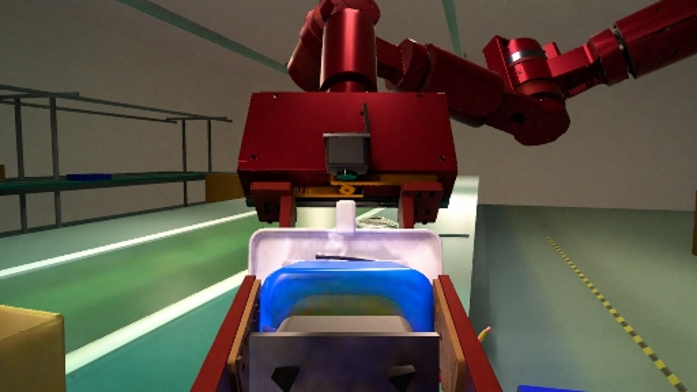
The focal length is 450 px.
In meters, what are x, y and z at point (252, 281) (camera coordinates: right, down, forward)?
(-0.032, 0.029, 0.151)

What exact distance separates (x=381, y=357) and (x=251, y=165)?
23.8 centimetres

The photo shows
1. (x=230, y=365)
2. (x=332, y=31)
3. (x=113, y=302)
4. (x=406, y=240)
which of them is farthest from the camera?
(x=113, y=302)

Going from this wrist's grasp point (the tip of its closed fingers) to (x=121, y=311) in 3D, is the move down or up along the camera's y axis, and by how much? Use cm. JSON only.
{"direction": "down", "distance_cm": 13.7}

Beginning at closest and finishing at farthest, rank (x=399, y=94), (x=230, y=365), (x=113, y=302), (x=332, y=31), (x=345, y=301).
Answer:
(x=230, y=365) < (x=345, y=301) < (x=399, y=94) < (x=332, y=31) < (x=113, y=302)

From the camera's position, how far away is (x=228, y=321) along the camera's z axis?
132 millimetres

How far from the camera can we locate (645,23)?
497mm

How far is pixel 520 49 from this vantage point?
591mm

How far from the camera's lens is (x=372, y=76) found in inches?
13.73

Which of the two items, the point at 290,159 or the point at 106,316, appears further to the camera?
the point at 106,316

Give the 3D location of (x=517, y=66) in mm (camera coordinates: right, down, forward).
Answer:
(215, -165, 571)

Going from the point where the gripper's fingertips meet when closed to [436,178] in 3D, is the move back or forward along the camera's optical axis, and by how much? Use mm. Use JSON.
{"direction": "forward", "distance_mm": 127}

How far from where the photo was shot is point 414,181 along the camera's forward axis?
0.284m

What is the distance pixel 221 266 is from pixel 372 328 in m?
0.951

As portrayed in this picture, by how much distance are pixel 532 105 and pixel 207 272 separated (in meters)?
0.688

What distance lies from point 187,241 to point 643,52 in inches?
44.01

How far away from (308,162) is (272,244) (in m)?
0.089

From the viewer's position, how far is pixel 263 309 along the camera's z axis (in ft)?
0.476

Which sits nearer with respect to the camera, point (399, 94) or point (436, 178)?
point (436, 178)

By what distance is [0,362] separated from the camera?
212 millimetres

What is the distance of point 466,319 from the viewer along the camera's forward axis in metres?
0.133

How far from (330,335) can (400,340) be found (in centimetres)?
1.0

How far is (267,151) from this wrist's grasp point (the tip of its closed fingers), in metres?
0.160

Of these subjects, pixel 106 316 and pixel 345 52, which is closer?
pixel 345 52

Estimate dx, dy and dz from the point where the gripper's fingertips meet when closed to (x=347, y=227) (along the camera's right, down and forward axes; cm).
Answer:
(0.0, -2.4, 4.8)

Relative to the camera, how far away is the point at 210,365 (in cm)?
11.6

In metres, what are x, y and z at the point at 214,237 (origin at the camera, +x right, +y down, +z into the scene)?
(-0.393, 0.122, 1.317)
